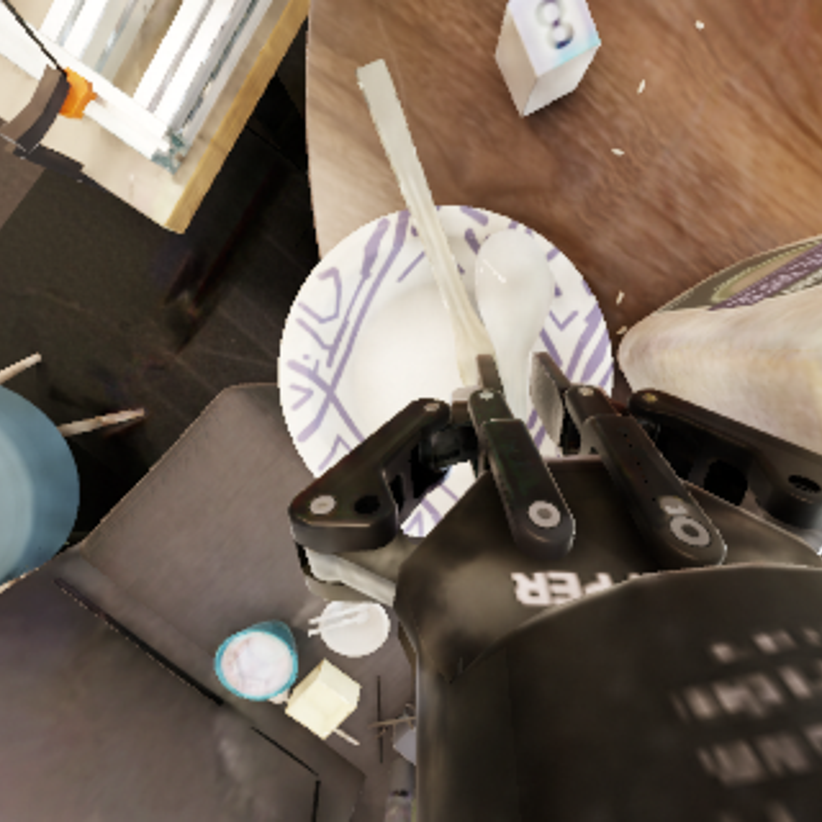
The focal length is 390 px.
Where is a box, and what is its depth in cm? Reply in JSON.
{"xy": [306, 699], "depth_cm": 102.4}
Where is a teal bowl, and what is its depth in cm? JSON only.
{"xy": [278, 633], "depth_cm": 89.5}
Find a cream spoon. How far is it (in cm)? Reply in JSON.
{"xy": [502, 278], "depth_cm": 15.6}
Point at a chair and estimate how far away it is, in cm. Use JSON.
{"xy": [6, 504], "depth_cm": 82.8}
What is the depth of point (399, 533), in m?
0.09
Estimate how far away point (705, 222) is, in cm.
20.2
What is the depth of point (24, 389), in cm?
123.1
